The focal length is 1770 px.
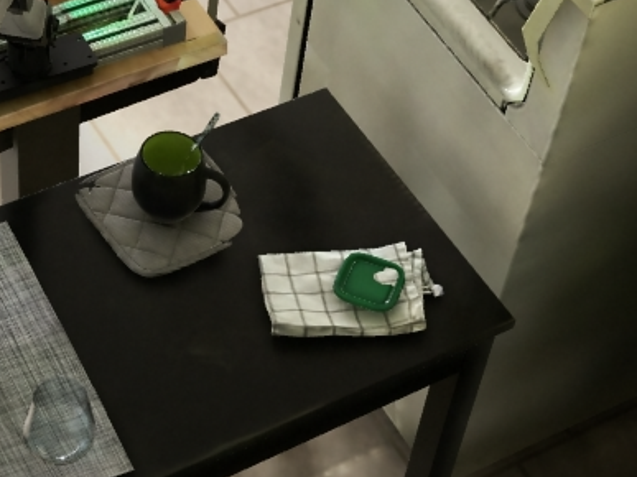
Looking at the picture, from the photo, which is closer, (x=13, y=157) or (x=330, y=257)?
(x=330, y=257)

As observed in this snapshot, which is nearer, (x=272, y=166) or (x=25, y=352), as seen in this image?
(x=25, y=352)

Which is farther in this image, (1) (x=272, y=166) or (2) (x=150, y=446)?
(1) (x=272, y=166)

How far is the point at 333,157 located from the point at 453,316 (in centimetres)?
32.8

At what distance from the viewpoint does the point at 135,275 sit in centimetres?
244.2

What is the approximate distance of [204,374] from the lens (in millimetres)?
2349

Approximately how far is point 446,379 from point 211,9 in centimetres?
71.8

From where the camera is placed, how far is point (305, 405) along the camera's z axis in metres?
2.336

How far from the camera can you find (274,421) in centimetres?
231.4

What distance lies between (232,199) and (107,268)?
221 millimetres

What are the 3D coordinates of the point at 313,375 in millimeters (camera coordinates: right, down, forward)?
(-7, 184, 2369)

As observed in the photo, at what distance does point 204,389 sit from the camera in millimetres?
2334

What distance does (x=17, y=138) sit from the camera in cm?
268.8

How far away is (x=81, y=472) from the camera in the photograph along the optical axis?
2.218 metres

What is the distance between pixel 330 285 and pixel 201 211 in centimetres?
21.3

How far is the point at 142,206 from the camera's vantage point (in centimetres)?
246.2

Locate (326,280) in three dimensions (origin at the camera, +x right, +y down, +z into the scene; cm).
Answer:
(1.1, 5.8, 245.3)
